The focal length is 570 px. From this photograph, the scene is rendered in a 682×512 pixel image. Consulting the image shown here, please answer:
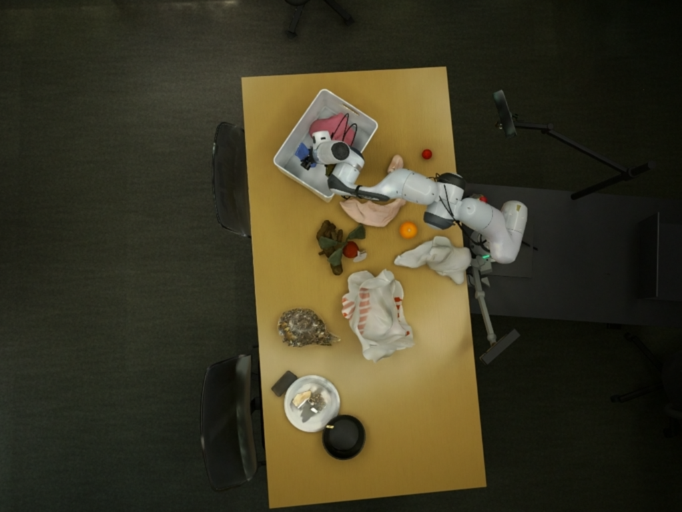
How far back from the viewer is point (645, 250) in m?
2.542

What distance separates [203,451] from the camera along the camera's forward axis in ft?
7.179

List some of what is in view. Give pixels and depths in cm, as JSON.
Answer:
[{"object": "white plate", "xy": [319, 400], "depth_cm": 238.7}, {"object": "artificial plant", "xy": [347, 251], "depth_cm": 238.1}, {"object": "chair", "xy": [222, 453], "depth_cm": 228.3}, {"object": "white plastic bag", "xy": [371, 294], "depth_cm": 242.4}, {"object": "white cloth", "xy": [441, 257], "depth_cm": 238.1}, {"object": "black bowl", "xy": [347, 444], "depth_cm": 237.7}]

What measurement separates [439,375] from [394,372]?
0.192m

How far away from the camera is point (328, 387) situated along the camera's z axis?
93.85 inches

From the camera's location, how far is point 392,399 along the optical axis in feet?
7.897

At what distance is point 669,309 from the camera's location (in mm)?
2643

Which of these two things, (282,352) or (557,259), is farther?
(557,259)

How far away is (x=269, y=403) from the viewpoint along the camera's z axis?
2.377m

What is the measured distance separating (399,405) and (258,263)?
2.779 feet

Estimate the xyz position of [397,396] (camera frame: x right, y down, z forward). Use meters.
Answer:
(0.241, 0.593, 2.409)

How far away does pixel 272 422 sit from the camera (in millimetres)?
2371

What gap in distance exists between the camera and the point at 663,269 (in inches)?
103.83

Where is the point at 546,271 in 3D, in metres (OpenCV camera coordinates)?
(0.947, 0.072, 2.625)

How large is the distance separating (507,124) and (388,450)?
4.555 feet

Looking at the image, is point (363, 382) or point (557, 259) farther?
point (557, 259)

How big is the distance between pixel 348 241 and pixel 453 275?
0.474 metres

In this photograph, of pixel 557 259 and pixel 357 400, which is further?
pixel 557 259
